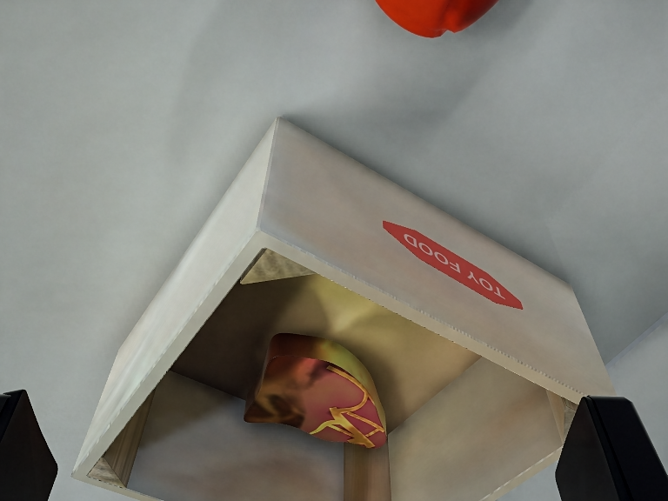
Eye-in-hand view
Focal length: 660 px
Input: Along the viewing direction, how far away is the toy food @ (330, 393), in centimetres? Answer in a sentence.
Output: Seen from the camera, the toy food @ (330, 393) lies at a depth of 26.9cm.
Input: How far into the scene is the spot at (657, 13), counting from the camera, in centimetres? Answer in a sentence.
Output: From the viewpoint of this photo, the spot at (657, 13) is 18.8cm away.
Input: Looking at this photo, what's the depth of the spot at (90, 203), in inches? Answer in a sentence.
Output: From where the picture was taken, the spot at (90, 203) is about 9.1in away.
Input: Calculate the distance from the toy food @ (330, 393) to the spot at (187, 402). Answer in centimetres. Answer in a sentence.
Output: In the real scene, the toy food @ (330, 393) and the spot at (187, 402) are separated by 6.0cm, point to point.
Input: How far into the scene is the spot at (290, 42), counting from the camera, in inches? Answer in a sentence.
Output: The range from the camera to the spot at (290, 42) is 7.6in.
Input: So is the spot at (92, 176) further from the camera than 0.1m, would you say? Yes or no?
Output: Yes
